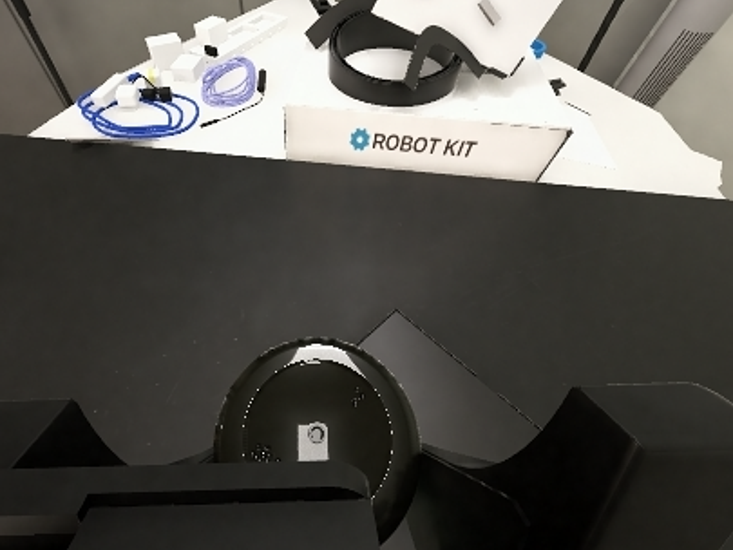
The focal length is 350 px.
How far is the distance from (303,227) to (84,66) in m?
1.517

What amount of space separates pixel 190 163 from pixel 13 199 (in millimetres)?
266

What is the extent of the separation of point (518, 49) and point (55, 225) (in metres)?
0.727

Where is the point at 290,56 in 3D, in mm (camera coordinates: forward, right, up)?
(837, -202, 540)

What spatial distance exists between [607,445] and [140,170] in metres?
0.644

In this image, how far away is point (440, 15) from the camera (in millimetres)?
536

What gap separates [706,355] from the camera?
1.546ft

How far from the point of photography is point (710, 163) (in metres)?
0.747

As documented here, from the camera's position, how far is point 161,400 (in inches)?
13.13

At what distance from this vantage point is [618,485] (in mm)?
52

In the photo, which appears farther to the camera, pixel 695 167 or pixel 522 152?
pixel 695 167

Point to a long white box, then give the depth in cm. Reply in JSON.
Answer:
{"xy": [447, 142], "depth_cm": 57.8}

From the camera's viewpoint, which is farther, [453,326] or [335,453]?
[453,326]

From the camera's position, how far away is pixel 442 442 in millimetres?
289

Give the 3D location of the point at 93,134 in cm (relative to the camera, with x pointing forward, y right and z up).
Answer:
(58.3, -52.7, 26.7)

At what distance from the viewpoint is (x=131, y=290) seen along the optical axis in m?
0.395

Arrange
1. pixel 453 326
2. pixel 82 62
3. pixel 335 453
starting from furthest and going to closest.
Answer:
pixel 82 62 → pixel 453 326 → pixel 335 453

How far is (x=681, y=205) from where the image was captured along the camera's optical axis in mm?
628
